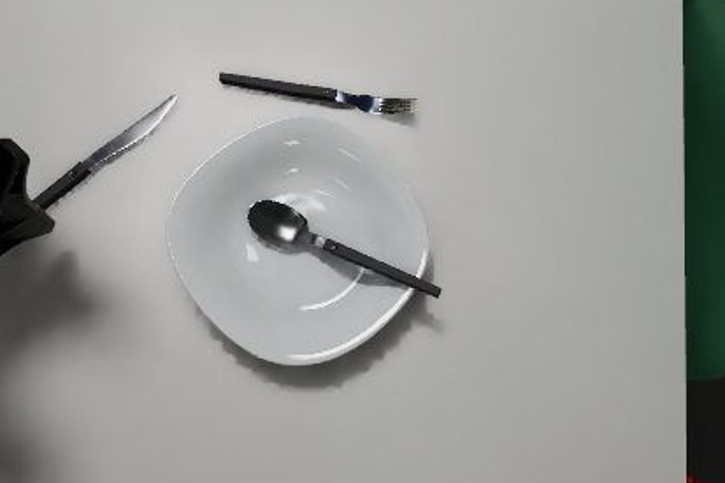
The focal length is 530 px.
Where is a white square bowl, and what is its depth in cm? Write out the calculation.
Pixel: (327, 292)
Opposite edges: (214, 323), (380, 156)
Apparent span = √((380 - 214)² + (323 - 156)²) = 235 px
Actual span ≈ 20.9 cm
Depth = focal length × actual span / apparent span = 530 × 20.9 / 235 = 47.1 cm
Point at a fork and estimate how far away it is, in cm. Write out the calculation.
Pixel: (308, 90)
Opposite edges: (219, 82), (415, 109)
Apparent span = √((415 - 219)² + (109 - 82)²) = 198 px
Actual span ≈ 19.5 cm
Depth = focal length × actual span / apparent span = 530 × 19.5 / 198 = 52.2 cm
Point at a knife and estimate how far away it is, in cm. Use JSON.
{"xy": [116, 143], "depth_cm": 49.2}
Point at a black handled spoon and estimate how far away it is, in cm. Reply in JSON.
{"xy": [274, 229], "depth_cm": 49.6}
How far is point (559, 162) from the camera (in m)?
0.565
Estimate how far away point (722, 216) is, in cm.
60.4
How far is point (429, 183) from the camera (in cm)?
53.7
